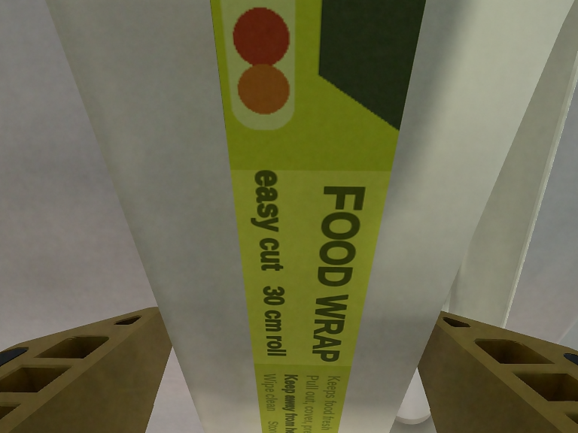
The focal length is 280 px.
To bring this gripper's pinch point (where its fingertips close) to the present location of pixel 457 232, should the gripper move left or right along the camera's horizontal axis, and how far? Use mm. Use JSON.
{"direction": "right", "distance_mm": 33}

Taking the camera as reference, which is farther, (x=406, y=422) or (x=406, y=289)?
(x=406, y=422)

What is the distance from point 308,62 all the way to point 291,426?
0.380 feet

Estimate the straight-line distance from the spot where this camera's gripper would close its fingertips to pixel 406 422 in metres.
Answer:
0.161

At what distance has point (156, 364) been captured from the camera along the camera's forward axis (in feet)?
0.285

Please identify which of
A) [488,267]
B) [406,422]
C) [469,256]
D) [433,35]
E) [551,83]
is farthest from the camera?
[406,422]

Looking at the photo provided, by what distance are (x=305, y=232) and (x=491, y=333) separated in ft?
0.190

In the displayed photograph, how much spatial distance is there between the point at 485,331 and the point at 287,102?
7.7cm

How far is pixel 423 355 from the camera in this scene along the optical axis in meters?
0.086

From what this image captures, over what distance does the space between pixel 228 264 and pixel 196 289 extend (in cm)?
1.2

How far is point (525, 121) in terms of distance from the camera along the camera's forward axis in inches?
3.84

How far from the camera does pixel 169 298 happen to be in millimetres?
68

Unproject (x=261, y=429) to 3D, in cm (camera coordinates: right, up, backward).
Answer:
(-1.0, -7.9, -10.4)

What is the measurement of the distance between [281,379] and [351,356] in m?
0.023

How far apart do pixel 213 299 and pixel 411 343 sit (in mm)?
52

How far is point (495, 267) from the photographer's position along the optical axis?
0.130 meters

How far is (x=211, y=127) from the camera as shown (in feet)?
0.150

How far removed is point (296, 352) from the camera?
0.078 meters

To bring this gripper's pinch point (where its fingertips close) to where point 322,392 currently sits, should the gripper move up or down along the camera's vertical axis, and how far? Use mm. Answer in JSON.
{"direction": "down", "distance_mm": 21}

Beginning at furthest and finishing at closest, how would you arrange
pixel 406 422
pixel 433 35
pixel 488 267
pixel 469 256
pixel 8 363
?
pixel 406 422 > pixel 469 256 > pixel 488 267 > pixel 8 363 > pixel 433 35

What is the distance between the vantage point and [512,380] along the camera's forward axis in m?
0.055

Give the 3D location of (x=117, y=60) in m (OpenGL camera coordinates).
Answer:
(-0.025, 0.023, -0.041)

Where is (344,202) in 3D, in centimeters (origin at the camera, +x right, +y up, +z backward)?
(1.0, 0.3, -5.2)

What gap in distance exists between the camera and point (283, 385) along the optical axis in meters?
0.087

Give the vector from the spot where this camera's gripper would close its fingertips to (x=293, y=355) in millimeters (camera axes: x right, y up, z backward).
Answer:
(1, -4, 16)

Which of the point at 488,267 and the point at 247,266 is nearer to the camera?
the point at 247,266
